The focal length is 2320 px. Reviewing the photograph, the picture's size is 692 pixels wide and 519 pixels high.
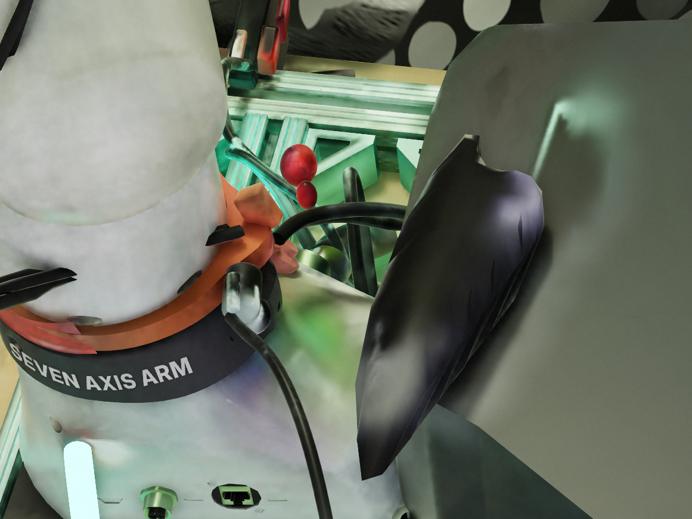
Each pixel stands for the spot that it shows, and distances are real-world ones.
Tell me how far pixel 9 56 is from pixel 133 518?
36.5cm

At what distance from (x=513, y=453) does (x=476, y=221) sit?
10.5 cm

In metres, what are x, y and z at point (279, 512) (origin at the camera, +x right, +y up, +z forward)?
(-0.032, -0.121, 1.110)

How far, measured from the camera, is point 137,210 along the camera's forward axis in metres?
0.86

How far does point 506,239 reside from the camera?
1003mm

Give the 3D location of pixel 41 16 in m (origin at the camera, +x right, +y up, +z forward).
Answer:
(-0.107, 0.085, 0.814)

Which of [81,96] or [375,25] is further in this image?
[375,25]

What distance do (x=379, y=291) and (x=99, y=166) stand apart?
0.19m

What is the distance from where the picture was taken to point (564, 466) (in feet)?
3.15

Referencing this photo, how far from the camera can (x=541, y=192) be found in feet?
3.36

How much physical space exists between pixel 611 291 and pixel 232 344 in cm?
17.5

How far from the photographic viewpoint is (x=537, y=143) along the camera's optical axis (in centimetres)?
106.8

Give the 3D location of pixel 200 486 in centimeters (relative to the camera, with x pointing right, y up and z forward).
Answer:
(-6.9, -10.7, 109.6)

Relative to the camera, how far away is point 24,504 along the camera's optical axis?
1150 millimetres

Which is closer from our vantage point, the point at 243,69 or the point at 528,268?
the point at 528,268

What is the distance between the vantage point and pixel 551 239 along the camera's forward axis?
3.388 ft

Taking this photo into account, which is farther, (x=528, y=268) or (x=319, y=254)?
(x=319, y=254)

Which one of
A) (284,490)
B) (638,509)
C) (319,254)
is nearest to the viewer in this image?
(638,509)

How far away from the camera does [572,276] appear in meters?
1.02

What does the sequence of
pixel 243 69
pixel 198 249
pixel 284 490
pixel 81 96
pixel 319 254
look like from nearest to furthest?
pixel 81 96
pixel 198 249
pixel 284 490
pixel 319 254
pixel 243 69

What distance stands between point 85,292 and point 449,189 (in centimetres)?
16.5

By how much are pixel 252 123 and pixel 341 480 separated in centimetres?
28.8

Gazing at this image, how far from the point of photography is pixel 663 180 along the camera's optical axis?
41.22 inches
